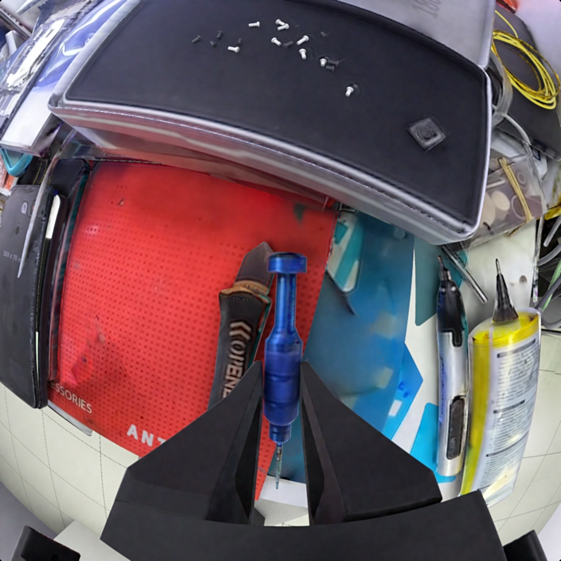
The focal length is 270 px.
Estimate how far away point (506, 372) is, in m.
0.094
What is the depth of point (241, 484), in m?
0.076
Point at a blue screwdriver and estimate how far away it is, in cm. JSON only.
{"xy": [276, 351], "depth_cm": 10.6}
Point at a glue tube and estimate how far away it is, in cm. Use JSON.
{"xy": [499, 378], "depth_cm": 9.6}
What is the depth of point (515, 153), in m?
0.113
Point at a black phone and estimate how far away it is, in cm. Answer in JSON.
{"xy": [43, 303], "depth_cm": 13.5}
